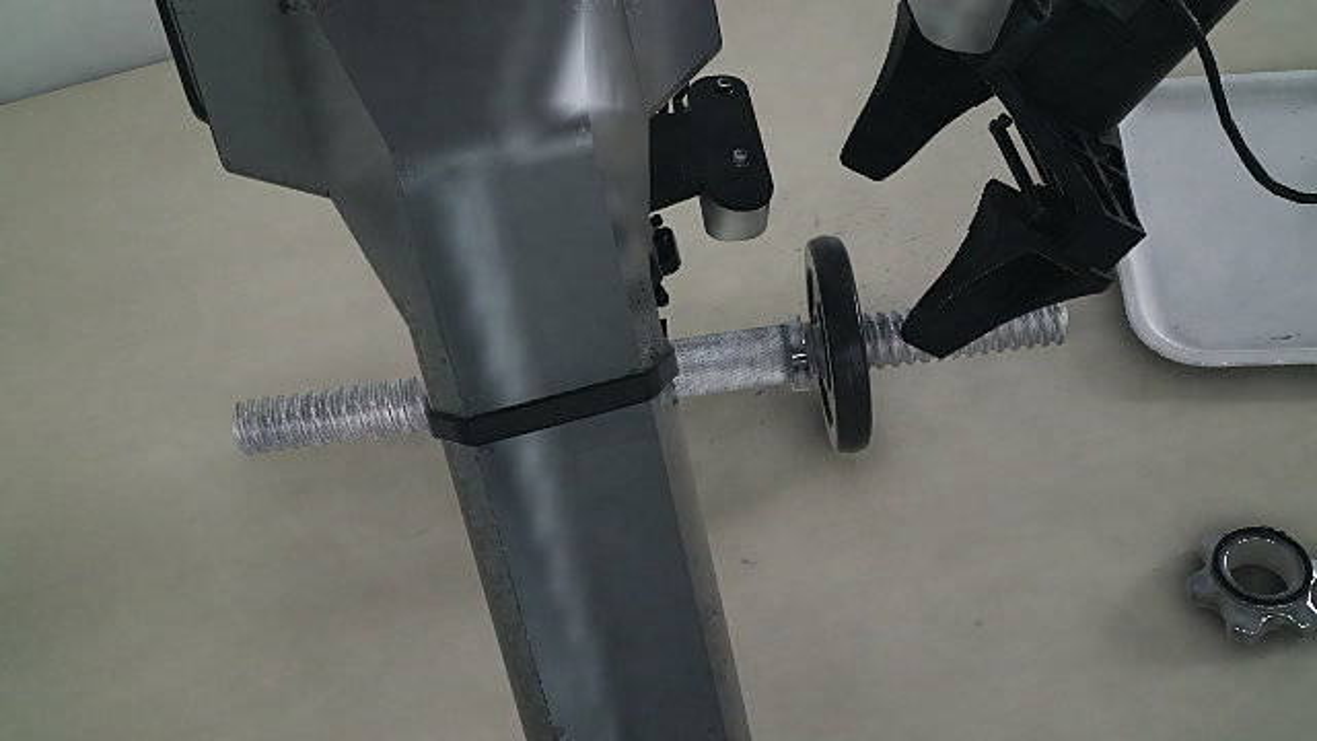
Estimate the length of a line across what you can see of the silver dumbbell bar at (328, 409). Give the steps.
Physical span: about 2.4 cm
Edge pixels: (326, 389), (333, 444)
Span in pixels = sqrt((333 - 326)^2 + (444 - 389)^2) = 55 px
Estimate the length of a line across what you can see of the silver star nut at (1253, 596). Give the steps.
Physical span: about 4.5 cm
Edge pixels: (1245, 527), (1258, 637)
Span in pixels = sqrt((1258 - 1245)^2 + (637 - 527)^2) = 111 px
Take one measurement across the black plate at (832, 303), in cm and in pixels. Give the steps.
Physical span: about 9.2 cm
Edge pixels: (824, 235), (854, 454)
Span in pixels = sqrt((854 - 824)^2 + (454 - 235)^2) = 221 px
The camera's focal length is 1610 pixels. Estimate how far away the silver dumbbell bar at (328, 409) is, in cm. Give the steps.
Distance from the camera = focal length * physical span / span in pixels = 1610 * 2.4 / 55 = 70.3 cm
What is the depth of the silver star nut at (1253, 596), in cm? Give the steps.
Distance from the camera = focal length * physical span / span in pixels = 1610 * 4.5 / 111 = 65.3 cm
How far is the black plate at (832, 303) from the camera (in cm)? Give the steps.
Distance from the camera = focal length * physical span / span in pixels = 1610 * 9.2 / 221 = 67.0 cm
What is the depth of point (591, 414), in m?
0.26
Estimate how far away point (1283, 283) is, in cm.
73.8
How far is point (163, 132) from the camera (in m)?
0.91
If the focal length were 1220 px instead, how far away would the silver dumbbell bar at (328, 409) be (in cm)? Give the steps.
Distance from the camera = focal length * physical span / span in pixels = 1220 * 2.4 / 55 = 53.2 cm
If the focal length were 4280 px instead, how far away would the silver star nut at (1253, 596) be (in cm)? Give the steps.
Distance from the camera = focal length * physical span / span in pixels = 4280 * 4.5 / 111 = 173.5 cm
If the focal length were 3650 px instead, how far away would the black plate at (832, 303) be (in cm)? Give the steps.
Distance from the camera = focal length * physical span / span in pixels = 3650 * 9.2 / 221 = 151.9 cm
